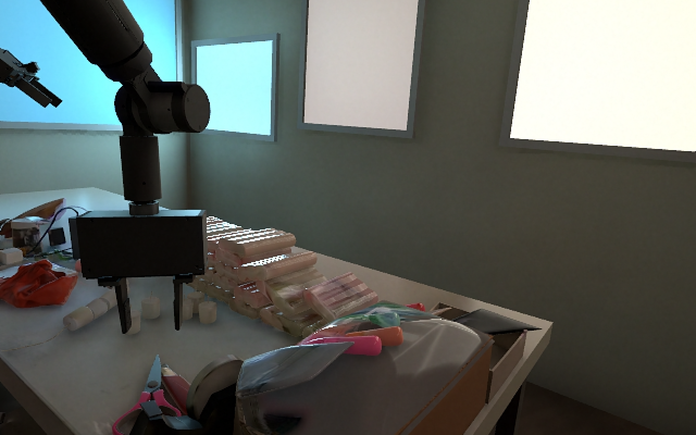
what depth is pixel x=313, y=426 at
about 46 centimetres
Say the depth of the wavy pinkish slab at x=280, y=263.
about 96 centimetres
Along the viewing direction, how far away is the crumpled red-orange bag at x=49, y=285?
about 97 centimetres
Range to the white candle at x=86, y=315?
about 89 centimetres
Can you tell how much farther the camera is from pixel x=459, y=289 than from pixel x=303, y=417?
about 180 centimetres
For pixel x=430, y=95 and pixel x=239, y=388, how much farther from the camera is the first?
about 173 centimetres
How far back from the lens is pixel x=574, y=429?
about 180 centimetres
